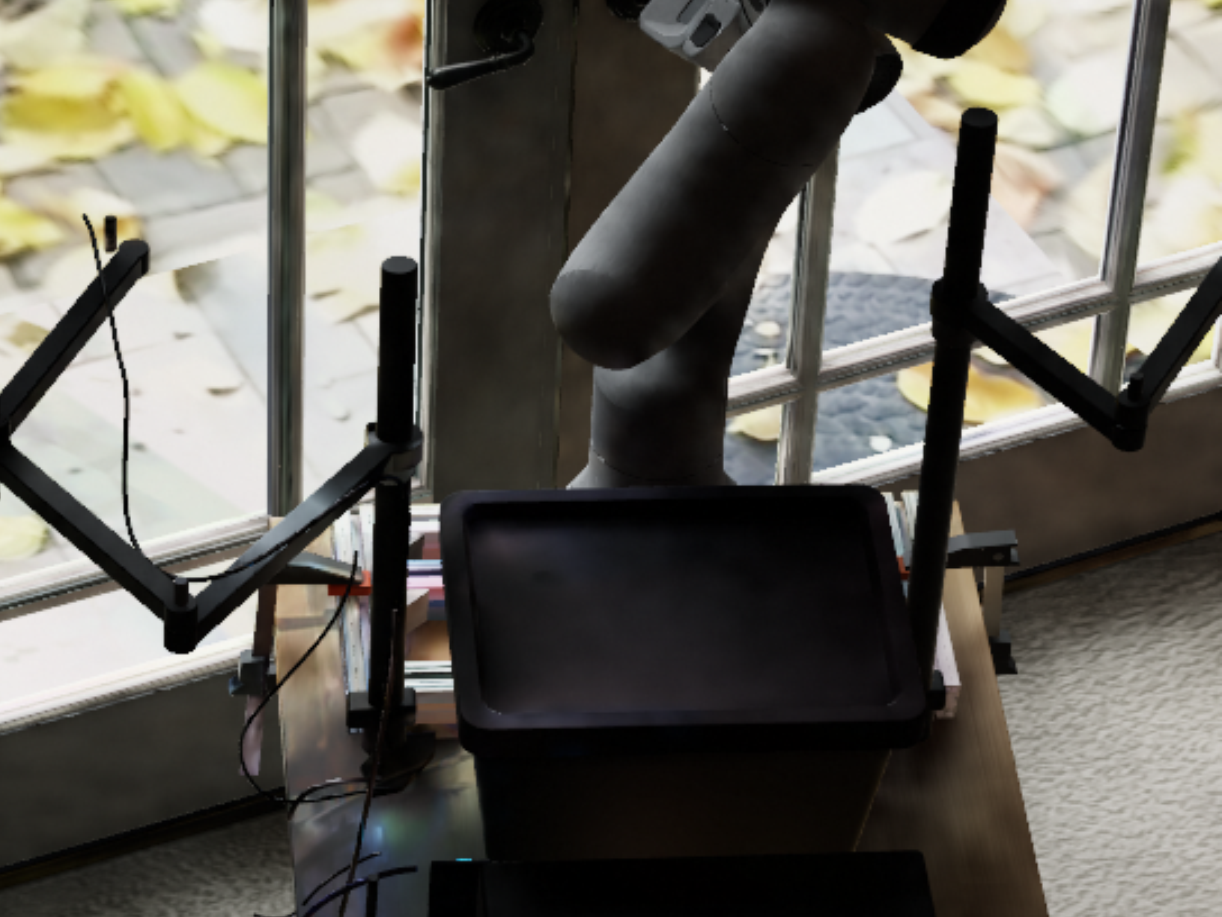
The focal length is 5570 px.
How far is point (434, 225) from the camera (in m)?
5.147
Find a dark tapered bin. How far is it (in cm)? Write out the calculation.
Pixel: (677, 574)
Opposite edges: (447, 624), (909, 615)
Size in pixels = √((909 - 447)² + (624 - 615)²) = 462 px
Physical size ≈ 36.0 cm
Distance from the camera = focal length × physical size / size in pixels = 5570 × 36.0 / 462 = 434.0 cm
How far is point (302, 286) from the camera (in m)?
5.127
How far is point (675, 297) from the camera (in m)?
4.372
